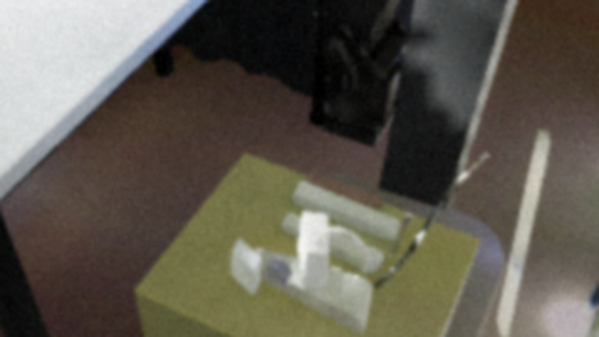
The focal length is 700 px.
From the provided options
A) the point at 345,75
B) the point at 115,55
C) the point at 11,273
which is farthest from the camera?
the point at 115,55

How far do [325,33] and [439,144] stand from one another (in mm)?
679

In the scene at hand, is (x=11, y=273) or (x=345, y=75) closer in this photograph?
(x=345, y=75)

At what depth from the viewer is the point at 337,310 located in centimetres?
81.1

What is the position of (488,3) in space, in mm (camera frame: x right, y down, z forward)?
(288, -250, 1106)

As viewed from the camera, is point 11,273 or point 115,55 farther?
point 115,55

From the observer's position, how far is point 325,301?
32.12 inches

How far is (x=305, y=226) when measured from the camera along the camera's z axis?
807mm

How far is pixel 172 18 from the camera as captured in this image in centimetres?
93.0

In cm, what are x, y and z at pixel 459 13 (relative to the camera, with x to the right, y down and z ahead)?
(25.1, -24.2, 113.7)

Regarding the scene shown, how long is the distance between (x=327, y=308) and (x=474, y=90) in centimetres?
55.6

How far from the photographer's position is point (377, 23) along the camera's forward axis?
66.2 centimetres

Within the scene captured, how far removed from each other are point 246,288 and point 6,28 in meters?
0.454

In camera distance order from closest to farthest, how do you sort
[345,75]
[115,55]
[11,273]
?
1. [345,75]
2. [11,273]
3. [115,55]

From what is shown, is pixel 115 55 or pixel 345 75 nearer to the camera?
pixel 345 75

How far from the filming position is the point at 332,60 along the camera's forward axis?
69.5 cm

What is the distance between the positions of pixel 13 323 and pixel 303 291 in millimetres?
368

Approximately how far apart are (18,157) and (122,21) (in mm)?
272

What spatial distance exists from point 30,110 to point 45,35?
149mm

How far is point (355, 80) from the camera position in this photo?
693 millimetres

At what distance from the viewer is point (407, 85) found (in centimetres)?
126.3

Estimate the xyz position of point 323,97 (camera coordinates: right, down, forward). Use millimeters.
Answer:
(61, -185, 1875)

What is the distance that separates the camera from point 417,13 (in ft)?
3.834
